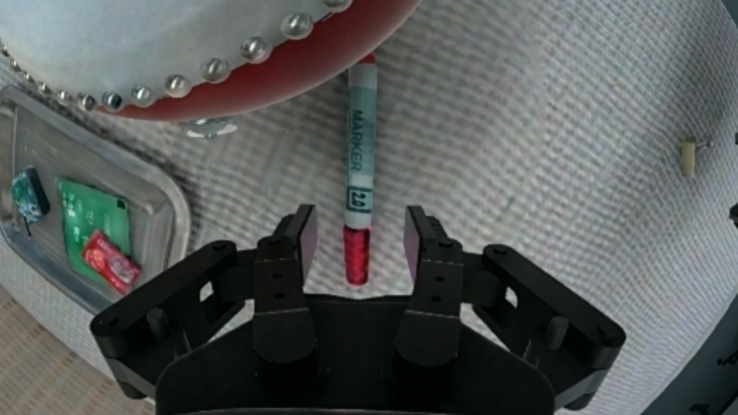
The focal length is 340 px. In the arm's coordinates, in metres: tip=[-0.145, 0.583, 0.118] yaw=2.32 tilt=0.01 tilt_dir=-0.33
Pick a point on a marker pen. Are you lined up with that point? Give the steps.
Marker pen: at (356, 202)
Where the gripper would land: (361, 192)
Error right in the image ~ -0.003 m
Error up in the image ~ -0.006 m
Image right, in the arm's axes = (cos(yaw), sin(yaw)) = (cos(2.32), sin(2.32)) = (-0.681, 0.732)
Image up, in the arm's axes = (-sin(yaw), cos(yaw)) = (-0.732, -0.681)
Move = error right * image right + error up * image up = -0.003 * (-0.681, 0.732) + (-0.006) * (-0.732, -0.681) = (0.006, 0.002) m
Target = tip + move = (-0.145, 0.583) + (0.006, 0.002) = (-0.139, 0.585) m
Length of the move = sqrt(0.006**2 + 0.002**2) = 0.006 m
Lined up (within 0.02 m)? 0.006 < 0.02, so yes
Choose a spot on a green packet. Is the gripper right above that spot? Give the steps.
Green packet: at (102, 215)
Where the gripper would land: (361, 192)
Error right in the image ~ -0.212 m
Error up in the image ~ -0.028 m
Image right, in the arm's axes = (cos(yaw), sin(yaw)) = (cos(2.32), sin(2.32)) = (-0.681, 0.732)
Image up, in the arm's axes = (-sin(yaw), cos(yaw)) = (-0.732, -0.681)
Move = error right * image right + error up * image up = -0.212 * (-0.681, 0.732) + (-0.028) * (-0.732, -0.681) = (0.165, -0.136) m
Target = tip + move = (-0.145, 0.583) + (0.165, -0.136) = (0.020, 0.447) m
Length of the move = sqrt(0.165**2 + (-0.136)**2) = 0.214 m
Lined up (within 0.02 m)? 0.214 >= 0.02, so no
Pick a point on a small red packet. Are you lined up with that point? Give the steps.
Small red packet: at (93, 254)
Where the gripper would land: (361, 192)
Error right in the image ~ -0.226 m
Error up in the image ~ -0.061 m
Image right, in the arm's axes = (cos(yaw), sin(yaw)) = (cos(2.32), sin(2.32)) = (-0.681, 0.732)
Image up, in the arm's axes = (-sin(yaw), cos(yaw)) = (-0.732, -0.681)
Move = error right * image right + error up * image up = -0.226 * (-0.681, 0.732) + (-0.061) * (-0.732, -0.681) = (0.199, -0.124) m
Target = tip + move = (-0.145, 0.583) + (0.199, -0.124) = (0.054, 0.459) m
Length of the move = sqrt(0.199**2 + (-0.124)**2) = 0.234 m
Lined up (within 0.02 m)? 0.234 >= 0.02, so no
